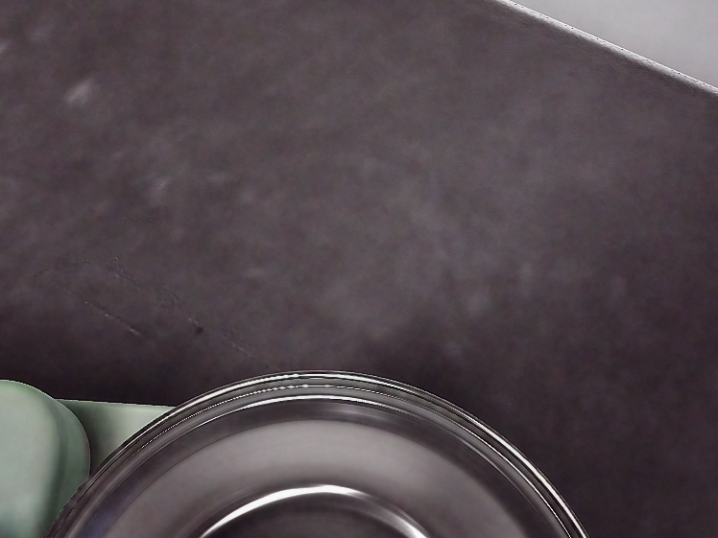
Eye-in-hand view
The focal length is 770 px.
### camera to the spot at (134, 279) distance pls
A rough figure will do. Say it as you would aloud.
thirty-nine centimetres

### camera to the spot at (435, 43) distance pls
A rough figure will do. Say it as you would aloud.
forty-seven centimetres

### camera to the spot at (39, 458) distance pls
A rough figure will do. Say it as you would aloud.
twenty-six centimetres

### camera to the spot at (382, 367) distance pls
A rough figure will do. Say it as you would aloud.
thirty-eight centimetres

